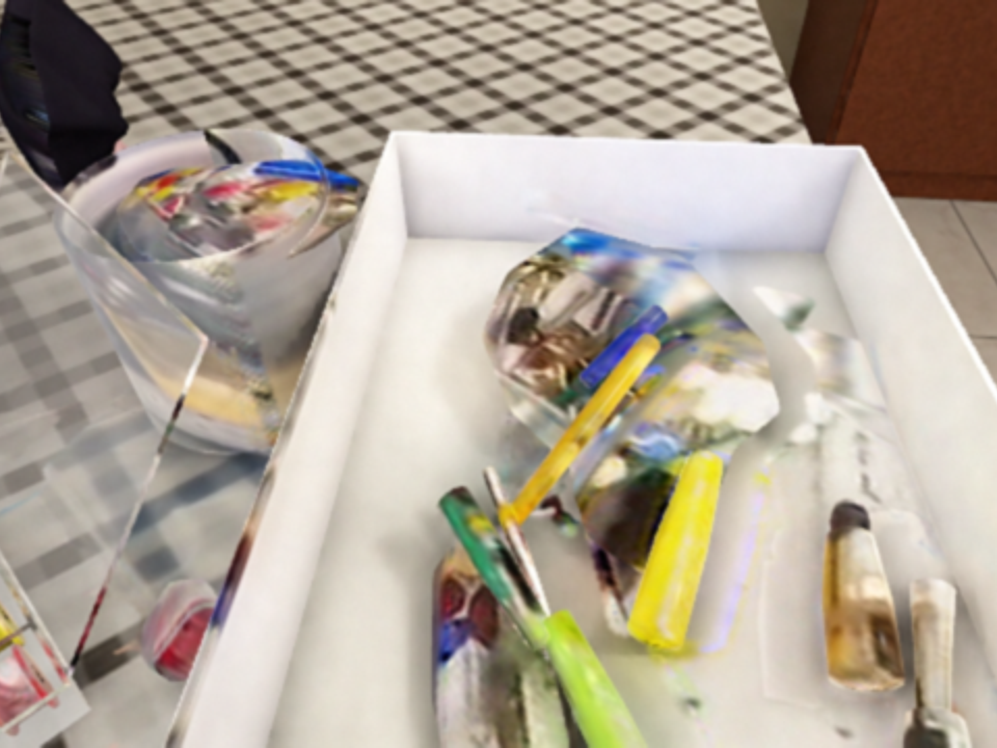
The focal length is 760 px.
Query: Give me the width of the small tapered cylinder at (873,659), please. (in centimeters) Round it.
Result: 2
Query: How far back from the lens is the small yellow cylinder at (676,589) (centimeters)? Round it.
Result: 21
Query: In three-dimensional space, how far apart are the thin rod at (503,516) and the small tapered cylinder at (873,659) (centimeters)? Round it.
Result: 10
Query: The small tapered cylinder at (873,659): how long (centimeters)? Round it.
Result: 6
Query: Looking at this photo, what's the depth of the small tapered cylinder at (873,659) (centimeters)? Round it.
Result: 19
